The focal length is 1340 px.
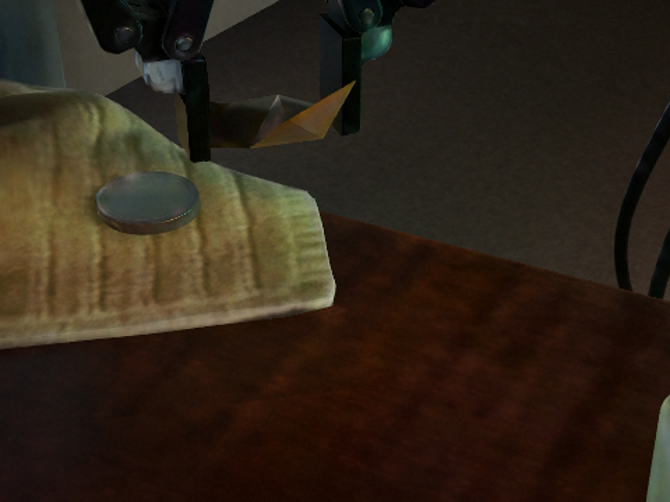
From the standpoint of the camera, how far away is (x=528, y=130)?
2208 millimetres

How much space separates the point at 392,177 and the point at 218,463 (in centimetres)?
166.4

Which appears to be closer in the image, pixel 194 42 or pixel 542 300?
pixel 194 42

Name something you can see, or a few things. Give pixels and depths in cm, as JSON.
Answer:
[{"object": "round disc", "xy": [155, 208], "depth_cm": 54.9}, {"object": "folded strip", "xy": [228, 123], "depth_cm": 46.1}]

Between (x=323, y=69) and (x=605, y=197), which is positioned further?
(x=605, y=197)

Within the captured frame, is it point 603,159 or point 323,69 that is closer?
point 323,69

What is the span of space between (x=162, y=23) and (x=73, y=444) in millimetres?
142

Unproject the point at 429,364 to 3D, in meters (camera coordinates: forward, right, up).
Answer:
(0.478, 0.034, -0.041)

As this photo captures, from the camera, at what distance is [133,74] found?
7.779ft

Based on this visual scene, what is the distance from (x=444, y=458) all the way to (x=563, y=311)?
0.094m

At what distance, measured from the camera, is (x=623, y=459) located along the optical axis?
0.435 m

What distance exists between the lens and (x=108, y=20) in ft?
1.312

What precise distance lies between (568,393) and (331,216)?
14.3 cm

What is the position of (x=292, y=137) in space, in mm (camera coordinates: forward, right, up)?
(445, -14, 38)

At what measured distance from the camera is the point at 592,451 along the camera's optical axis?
17.27 inches

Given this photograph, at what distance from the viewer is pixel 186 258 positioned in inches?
20.81

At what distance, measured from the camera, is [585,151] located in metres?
2.148

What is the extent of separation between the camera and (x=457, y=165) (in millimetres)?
2115
